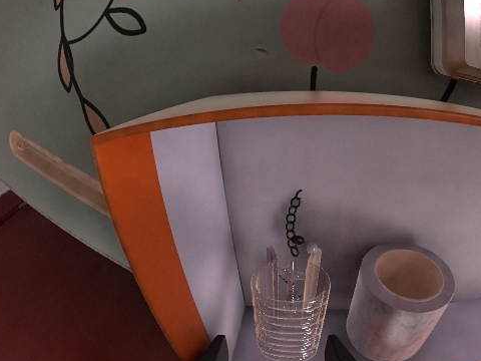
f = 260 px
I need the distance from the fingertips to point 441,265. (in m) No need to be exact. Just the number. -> 0.08
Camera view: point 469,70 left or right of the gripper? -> right
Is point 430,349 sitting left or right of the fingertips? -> right
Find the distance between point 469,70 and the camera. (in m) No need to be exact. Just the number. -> 0.06
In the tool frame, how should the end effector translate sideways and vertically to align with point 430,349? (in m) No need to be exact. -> right by 0.09; down by 0.03
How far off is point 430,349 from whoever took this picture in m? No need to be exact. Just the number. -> 0.12
